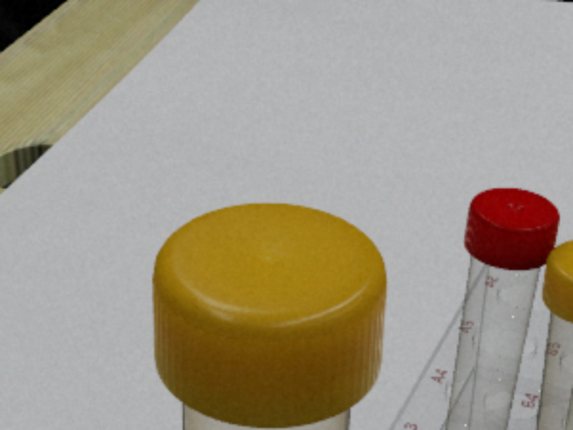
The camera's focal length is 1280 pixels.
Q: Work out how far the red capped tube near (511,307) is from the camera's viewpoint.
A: 306 millimetres
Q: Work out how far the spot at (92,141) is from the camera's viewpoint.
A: 597 millimetres
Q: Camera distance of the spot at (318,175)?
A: 571 millimetres
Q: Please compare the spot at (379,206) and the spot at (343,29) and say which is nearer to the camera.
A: The spot at (379,206)
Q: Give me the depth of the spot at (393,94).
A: 645 millimetres
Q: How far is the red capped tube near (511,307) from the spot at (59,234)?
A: 264 millimetres
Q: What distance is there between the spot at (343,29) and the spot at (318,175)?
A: 170 millimetres
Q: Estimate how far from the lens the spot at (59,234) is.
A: 525 millimetres
